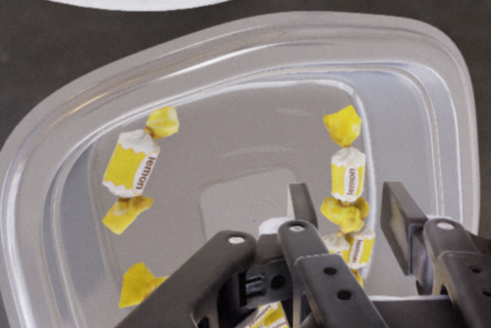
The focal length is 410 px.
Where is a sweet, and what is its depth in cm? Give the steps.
Position in the image: (337, 124)
Edge pixels: (341, 226), (345, 107)
Apparent span = sqrt((345 - 341)^2 + (226 - 107)^2) = 119 px
Physical span ≈ 5.8 cm
Depth = focal length * physical span / apparent span = 410 * 5.8 / 119 = 20.0 cm
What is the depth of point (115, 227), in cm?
16.1
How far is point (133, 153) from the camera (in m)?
0.15
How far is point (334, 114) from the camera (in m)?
0.18
